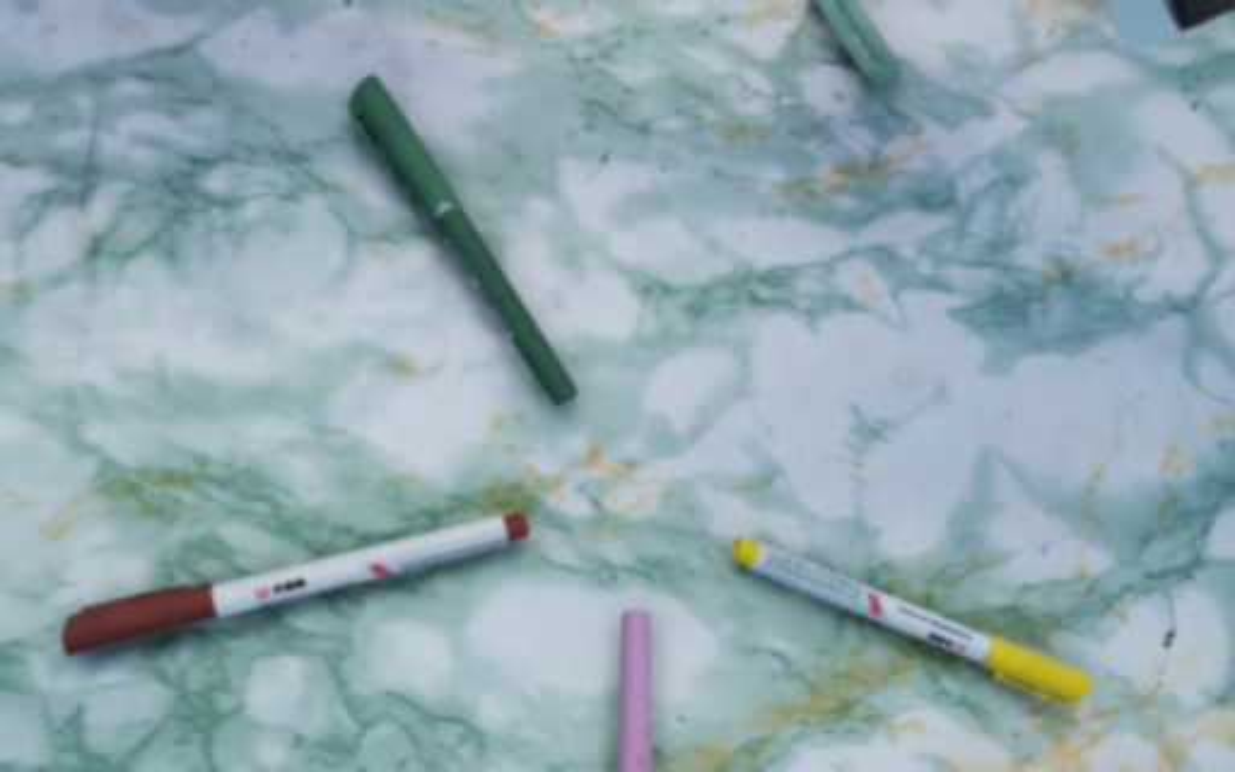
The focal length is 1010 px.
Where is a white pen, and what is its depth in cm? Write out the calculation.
Position in the image: (406, 548)
Edge pixels: (214, 601), (527, 523)
Size in pixels = sqrt((527 - 214)^2 + (601 - 523)^2) = 323 px
Real size ≈ 10.0 cm
Distance from the camera = focal length * real size / size in pixels = 1010 * 10.0 / 323 = 31.3 cm
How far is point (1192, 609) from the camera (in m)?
0.401
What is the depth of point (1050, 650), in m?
0.381
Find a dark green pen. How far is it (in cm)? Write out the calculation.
Position in the image: (527, 343)
Edge pixels: (440, 205), (570, 400)
Size in pixels = sqrt((570 - 440)^2 + (400 - 205)^2) = 234 px
Real size ≈ 8.3 cm
Distance from the camera = focal length * real size / size in pixels = 1010 * 8.3 / 234 = 35.8 cm
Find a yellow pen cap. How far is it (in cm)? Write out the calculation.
Position in the image: (1043, 667)
Edge pixels: (989, 655), (1087, 694)
Size in pixels = sqrt((1087 - 989)^2 + (694 - 655)^2) = 105 px
Real size ≈ 4.0 cm
Distance from the camera = focal length * real size / size in pixels = 1010 * 4.0 / 105 = 38.5 cm
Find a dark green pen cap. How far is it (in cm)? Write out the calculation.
Position in the image: (375, 109)
Edge pixels: (357, 88), (438, 210)
Size in pixels = sqrt((438 - 357)^2 + (210 - 88)^2) = 146 px
Real size ≈ 5.4 cm
Distance from the camera = focal length * real size / size in pixels = 1010 * 5.4 / 146 = 37.4 cm
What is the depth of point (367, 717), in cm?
32.0
